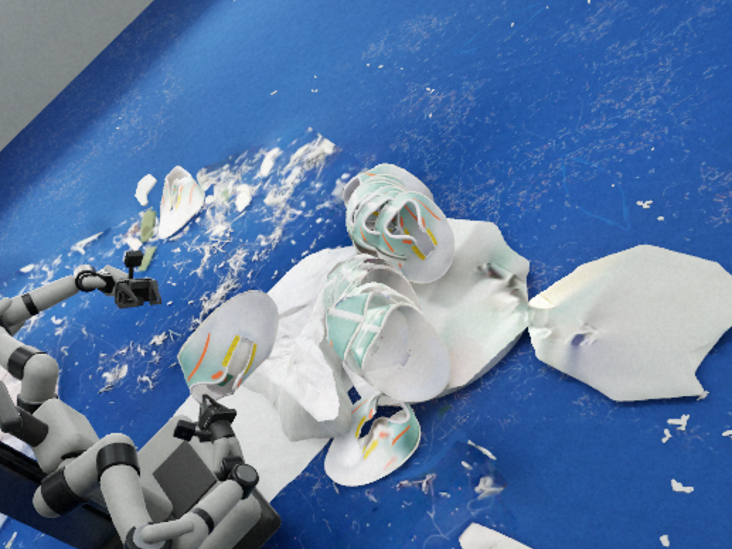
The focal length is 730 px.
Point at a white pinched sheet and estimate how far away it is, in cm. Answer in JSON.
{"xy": [622, 310], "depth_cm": 175.0}
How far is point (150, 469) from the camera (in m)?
2.05
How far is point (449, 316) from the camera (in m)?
2.01
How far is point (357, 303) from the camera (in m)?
1.73
